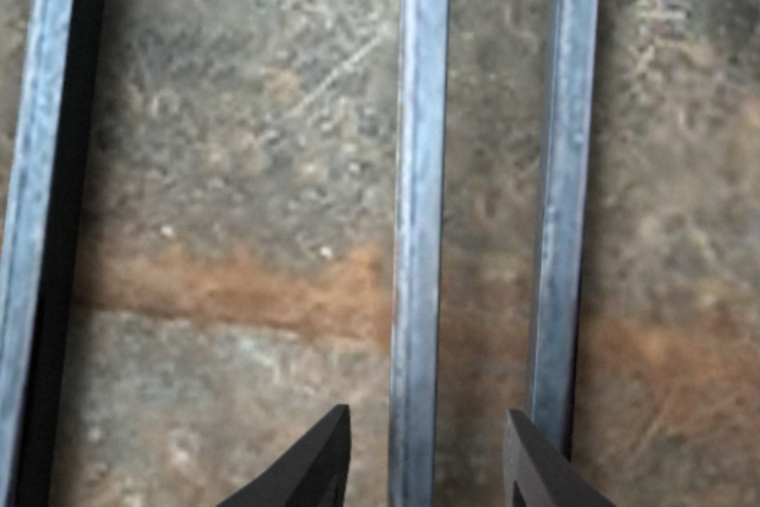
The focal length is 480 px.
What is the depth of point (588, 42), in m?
0.12
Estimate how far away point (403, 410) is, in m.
0.11
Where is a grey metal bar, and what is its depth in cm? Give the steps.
Location: (429, 52)
Endpoints: (393, 245), (441, 246)
Size in pixels = √((441 − 393)² + (246 − 245)²) = 48 px
Physical size ≈ 1.1 cm
Depth = focal length × physical size / size in pixels = 480 × 1.1 / 48 = 11.0 cm
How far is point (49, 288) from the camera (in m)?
0.12
